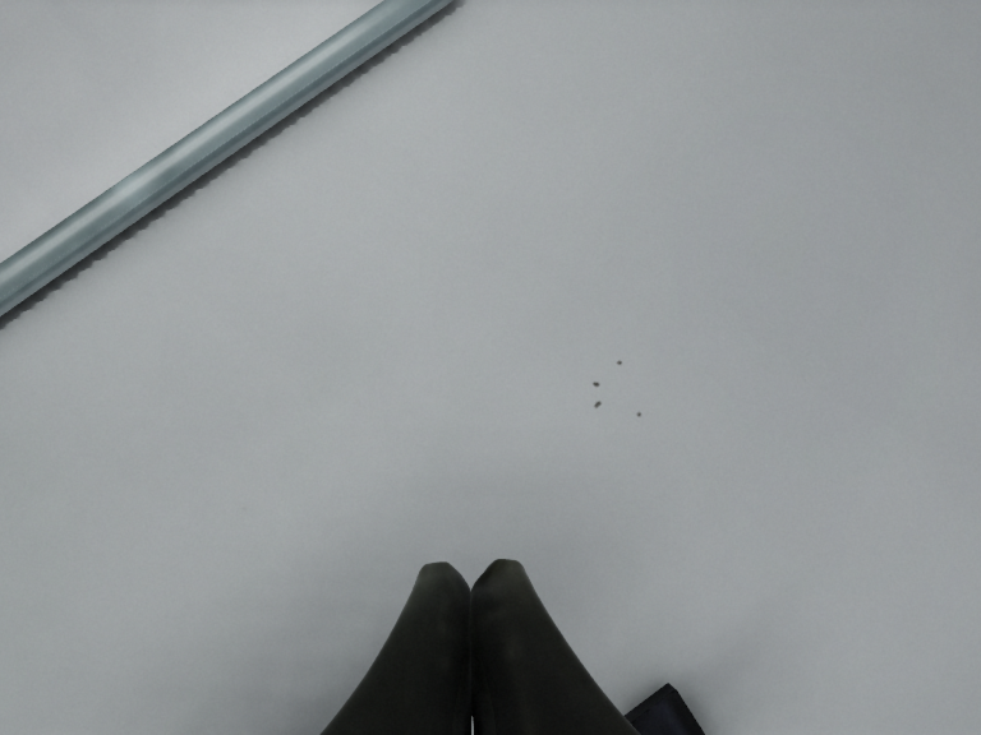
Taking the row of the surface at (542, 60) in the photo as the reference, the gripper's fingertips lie below it.
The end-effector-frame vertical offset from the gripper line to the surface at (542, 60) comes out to 3 in up.
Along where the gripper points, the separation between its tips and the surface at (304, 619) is 4 in.
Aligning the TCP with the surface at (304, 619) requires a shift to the left.
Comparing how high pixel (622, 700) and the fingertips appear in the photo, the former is lower.
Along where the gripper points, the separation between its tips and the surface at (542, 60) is 7 in.
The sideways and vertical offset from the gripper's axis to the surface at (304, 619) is 2 in left and 3 in down.
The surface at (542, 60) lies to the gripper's right.
